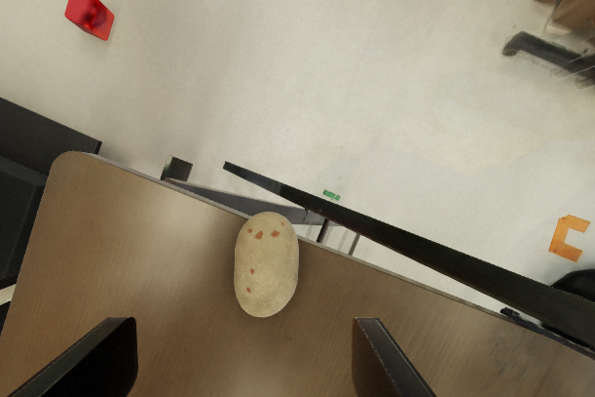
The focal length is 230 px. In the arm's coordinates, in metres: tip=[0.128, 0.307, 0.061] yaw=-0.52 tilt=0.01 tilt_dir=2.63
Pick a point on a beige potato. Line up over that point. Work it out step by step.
Beige potato: at (270, 267)
Going straight down, the gripper lands at: (259, 275)
Gap right in the picture ≈ 0.006 m
Gap up in the picture ≈ 0.004 m
Picture right, in the arm's axes = (cos(yaw), sin(yaw)) = (cos(-0.52), sin(-0.52)) = (0.868, -0.497)
Picture up, in the arm's axes = (-sin(yaw), cos(yaw)) = (0.497, 0.868)
Move = gap right * picture right + gap up * picture up = 0.006 * (0.868, -0.497) + 0.004 * (0.497, 0.868) = (0.007, 0.000) m
Goal = tip + move = (0.128, 0.307) + (0.007, 0.000) = (0.135, 0.307) m
Distance to move = sqrt(0.007^2 + 0.000^2) = 0.007 m
Lined up to begin with (within 0.02 m)? 0.007 < 0.02, so yes
